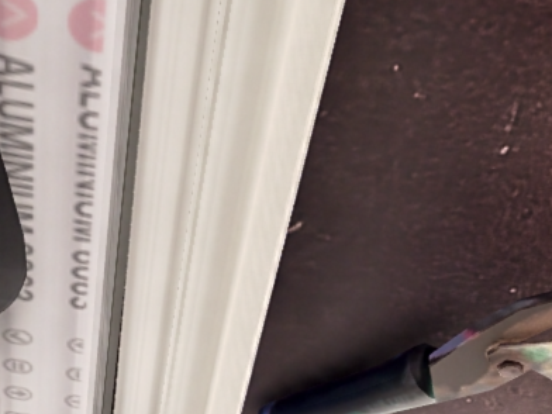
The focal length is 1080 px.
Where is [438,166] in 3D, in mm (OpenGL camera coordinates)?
(57, 14, -380)

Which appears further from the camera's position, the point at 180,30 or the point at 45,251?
the point at 45,251

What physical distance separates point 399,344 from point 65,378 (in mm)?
140

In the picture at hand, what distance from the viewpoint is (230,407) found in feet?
1.385

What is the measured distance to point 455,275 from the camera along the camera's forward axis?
0.421 metres

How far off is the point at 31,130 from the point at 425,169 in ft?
0.459

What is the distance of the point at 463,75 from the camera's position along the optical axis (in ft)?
1.146

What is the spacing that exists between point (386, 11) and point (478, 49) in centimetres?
3.2

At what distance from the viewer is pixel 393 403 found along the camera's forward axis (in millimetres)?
443

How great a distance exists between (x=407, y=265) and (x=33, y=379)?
0.493 feet

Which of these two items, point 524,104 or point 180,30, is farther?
point 524,104

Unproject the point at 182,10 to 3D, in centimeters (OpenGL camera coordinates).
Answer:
(-2.5, 5.2, -28.5)

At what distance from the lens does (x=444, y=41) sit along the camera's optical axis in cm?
34.1

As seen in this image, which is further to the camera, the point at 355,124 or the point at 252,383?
the point at 252,383

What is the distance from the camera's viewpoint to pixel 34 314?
386 millimetres

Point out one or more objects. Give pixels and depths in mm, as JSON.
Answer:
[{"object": "tin snips", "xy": [463, 359], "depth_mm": 404}]

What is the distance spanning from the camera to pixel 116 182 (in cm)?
34.6

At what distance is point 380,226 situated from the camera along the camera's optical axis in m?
0.407
